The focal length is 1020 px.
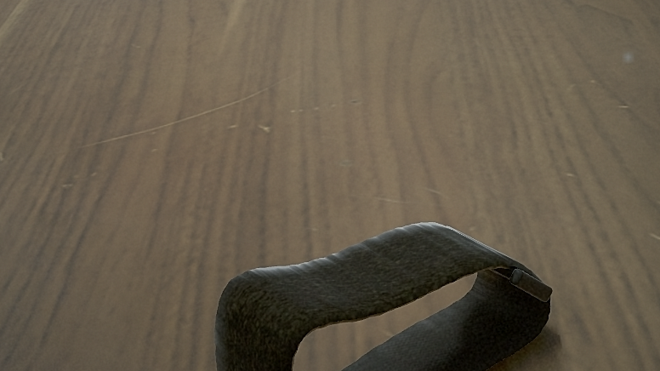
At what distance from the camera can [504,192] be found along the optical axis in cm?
32.5

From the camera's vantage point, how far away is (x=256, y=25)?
0.451 meters

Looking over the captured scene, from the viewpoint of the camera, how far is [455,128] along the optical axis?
0.362 meters

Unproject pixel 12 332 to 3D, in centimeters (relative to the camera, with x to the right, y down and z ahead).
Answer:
(-8.7, 4.0, 27.8)

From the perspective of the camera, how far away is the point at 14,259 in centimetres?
30.7

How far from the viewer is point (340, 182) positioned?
1.099 feet

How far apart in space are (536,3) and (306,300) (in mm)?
286

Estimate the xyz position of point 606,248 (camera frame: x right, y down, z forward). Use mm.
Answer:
(80, 18, 297)

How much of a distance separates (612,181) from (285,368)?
165 millimetres

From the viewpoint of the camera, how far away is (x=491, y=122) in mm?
365

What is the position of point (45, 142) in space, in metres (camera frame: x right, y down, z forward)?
(-0.104, -0.016, 0.369)

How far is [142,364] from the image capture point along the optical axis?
0.865 ft

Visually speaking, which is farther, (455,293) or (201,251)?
(201,251)

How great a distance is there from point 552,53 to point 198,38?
0.151 m

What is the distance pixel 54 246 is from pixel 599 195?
17.0cm

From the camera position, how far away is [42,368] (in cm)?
26.4

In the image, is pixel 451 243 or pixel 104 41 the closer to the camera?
pixel 451 243

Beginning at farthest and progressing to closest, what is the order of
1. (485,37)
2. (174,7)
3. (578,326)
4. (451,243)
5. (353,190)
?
1. (174,7)
2. (485,37)
3. (353,190)
4. (578,326)
5. (451,243)

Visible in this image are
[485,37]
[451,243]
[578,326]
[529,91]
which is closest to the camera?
[451,243]

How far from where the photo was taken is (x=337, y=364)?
26.0cm

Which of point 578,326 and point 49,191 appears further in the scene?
point 49,191

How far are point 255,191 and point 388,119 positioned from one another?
6.5 centimetres

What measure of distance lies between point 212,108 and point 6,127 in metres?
0.078
